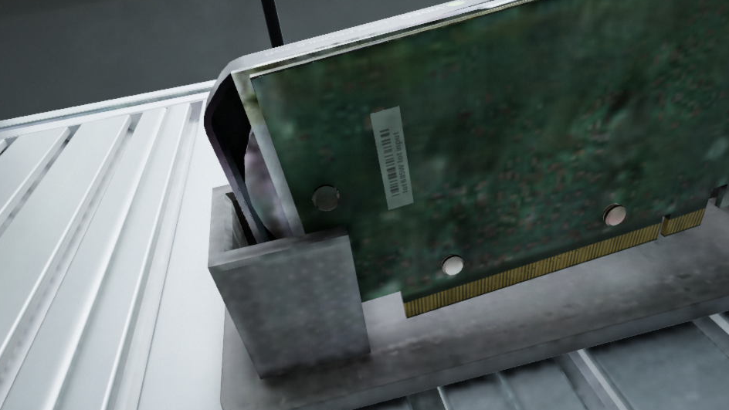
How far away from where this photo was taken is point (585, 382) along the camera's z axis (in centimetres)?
12.4

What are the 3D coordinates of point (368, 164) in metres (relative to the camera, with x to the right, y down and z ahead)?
(0.001, -0.008, 0.089)

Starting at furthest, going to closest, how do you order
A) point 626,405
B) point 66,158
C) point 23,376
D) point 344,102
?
point 66,158 > point 23,376 > point 626,405 > point 344,102

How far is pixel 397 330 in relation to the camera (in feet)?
0.395

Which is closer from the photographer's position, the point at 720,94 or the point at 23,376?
the point at 720,94

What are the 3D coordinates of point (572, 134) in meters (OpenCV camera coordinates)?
(0.044, -0.015, 0.096)

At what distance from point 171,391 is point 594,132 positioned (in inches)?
4.92

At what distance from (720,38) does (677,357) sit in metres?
0.076

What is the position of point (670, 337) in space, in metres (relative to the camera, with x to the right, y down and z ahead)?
(0.080, 0.035, 0.119)

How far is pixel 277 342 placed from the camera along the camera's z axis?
107 millimetres

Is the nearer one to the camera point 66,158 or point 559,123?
point 559,123

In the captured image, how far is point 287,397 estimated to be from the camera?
0.108m

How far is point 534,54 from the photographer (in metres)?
0.084

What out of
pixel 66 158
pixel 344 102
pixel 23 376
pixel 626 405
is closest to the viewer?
pixel 344 102

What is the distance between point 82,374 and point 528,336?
0.127 metres

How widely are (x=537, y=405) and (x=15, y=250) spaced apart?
206 millimetres

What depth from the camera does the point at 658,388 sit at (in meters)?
0.108

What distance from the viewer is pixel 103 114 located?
307mm

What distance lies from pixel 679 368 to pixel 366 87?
0.104m

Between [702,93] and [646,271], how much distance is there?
5.2 centimetres

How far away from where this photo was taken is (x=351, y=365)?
11.3 cm

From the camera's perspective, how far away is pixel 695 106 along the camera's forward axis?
10.0 centimetres
